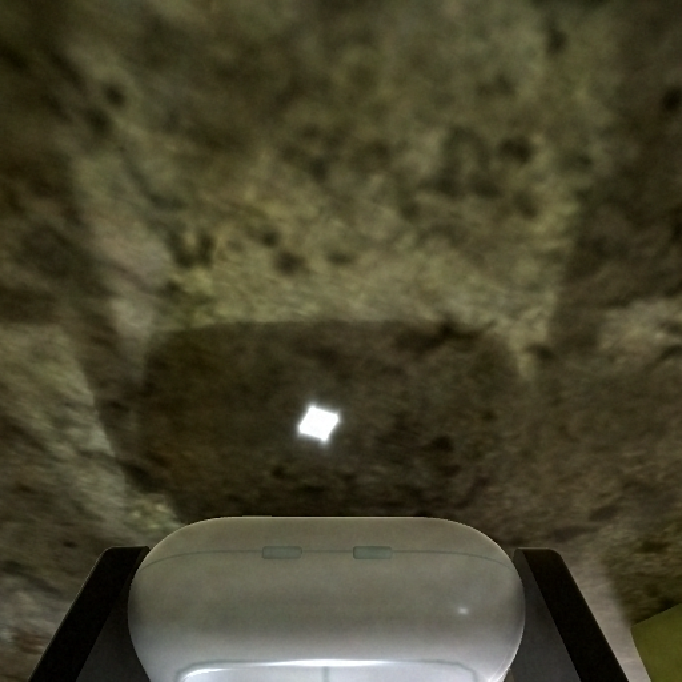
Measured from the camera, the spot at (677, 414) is 3 inches away.
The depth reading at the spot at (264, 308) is 3 inches.
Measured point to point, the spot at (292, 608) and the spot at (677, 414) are 3 inches apart.
